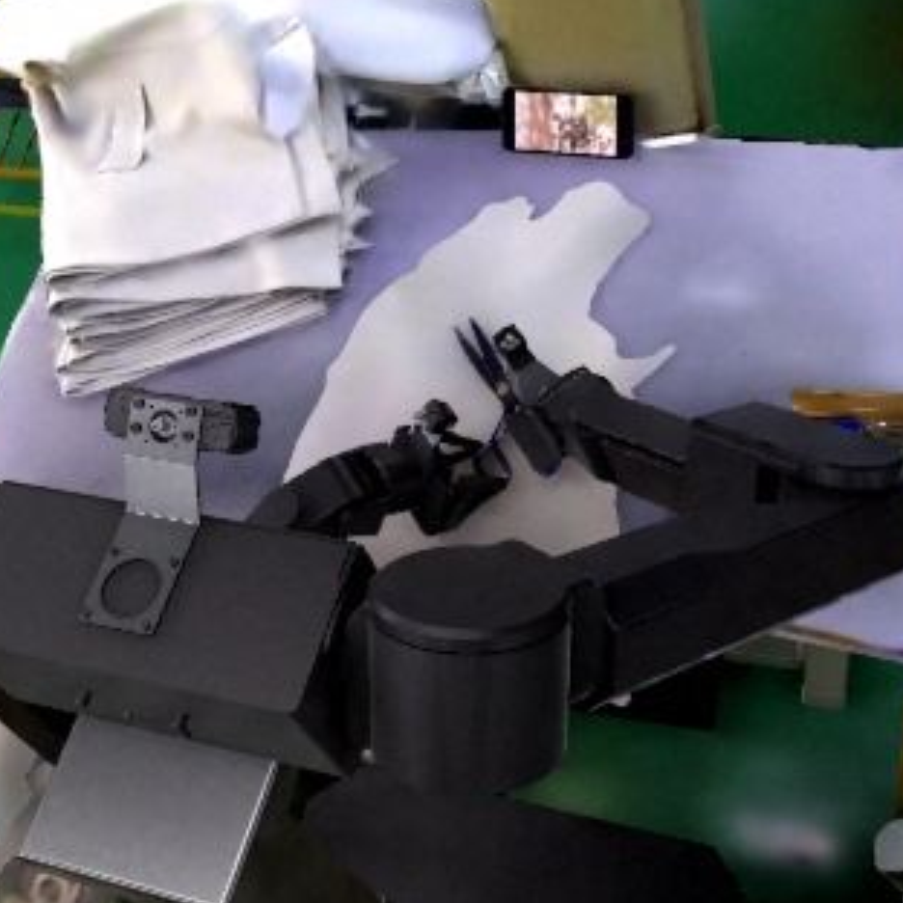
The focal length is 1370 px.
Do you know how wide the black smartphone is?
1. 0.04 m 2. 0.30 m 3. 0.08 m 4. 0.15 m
3.
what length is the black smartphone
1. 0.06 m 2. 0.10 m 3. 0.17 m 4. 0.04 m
3.
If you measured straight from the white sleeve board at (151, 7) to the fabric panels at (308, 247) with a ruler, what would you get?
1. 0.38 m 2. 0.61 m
1.
